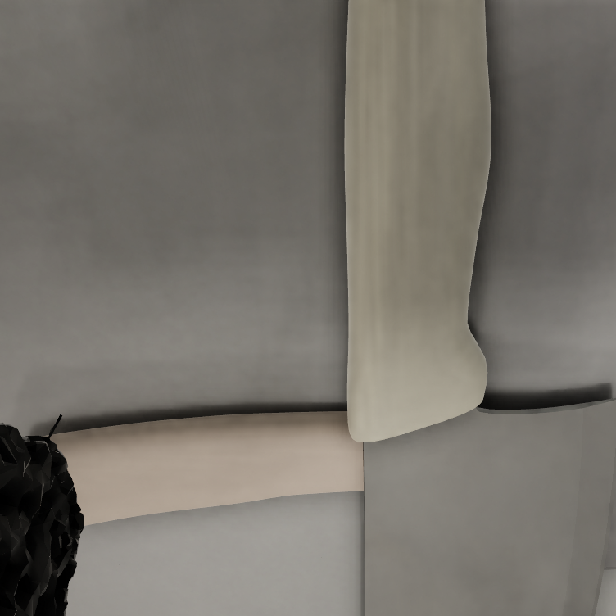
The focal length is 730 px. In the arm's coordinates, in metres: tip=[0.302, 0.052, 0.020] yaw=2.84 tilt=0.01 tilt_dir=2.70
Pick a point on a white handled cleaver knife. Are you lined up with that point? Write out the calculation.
White handled cleaver knife: pixel (542, 484)
Where the gripper would land: (377, 260)
Gap right in the image: about 0.041 m
Gap up in the image: about -0.063 m
Image right, in the arm's axes = (cos(yaw), sin(yaw)) = (cos(2.84), sin(2.84)) = (-0.955, 0.297)
Image up, in the arm's axes = (-sin(yaw), cos(yaw)) = (-0.297, -0.955)
Move = gap right * image right + gap up * image up = 0.041 * (-0.955, 0.297) + (-0.063) * (-0.297, -0.955) = (-0.020, 0.072) m
Goal = tip + move = (0.302, 0.052) + (-0.020, 0.072) = (0.282, 0.124) m
Distance to move = sqrt((-0.020)^2 + 0.072^2) = 0.075 m
Lined up (within 0.02 m)? 0.075 >= 0.02, so no
